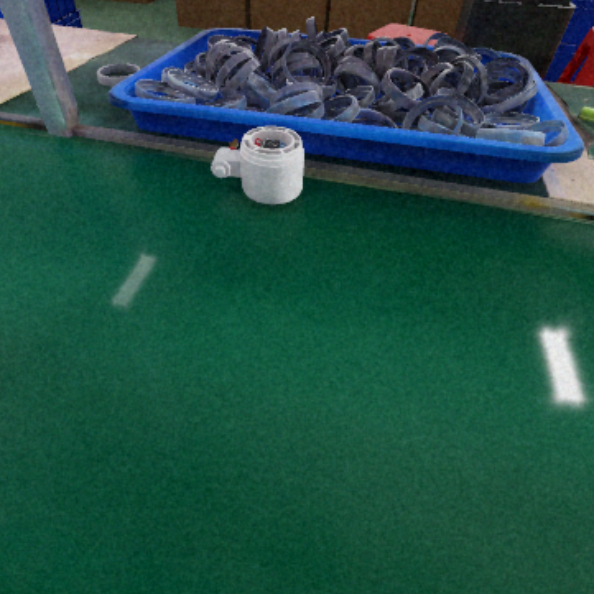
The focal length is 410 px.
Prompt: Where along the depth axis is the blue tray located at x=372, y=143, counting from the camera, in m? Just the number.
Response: 0.393

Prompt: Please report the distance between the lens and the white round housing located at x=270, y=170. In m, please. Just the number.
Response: 0.339

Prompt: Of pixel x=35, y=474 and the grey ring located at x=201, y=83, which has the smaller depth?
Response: pixel x=35, y=474

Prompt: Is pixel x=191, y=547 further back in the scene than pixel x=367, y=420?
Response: No.

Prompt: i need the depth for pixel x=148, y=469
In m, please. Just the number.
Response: 0.213

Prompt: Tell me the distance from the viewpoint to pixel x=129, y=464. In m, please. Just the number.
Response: 0.214

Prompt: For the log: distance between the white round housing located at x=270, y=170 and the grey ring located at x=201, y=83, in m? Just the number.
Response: 0.229

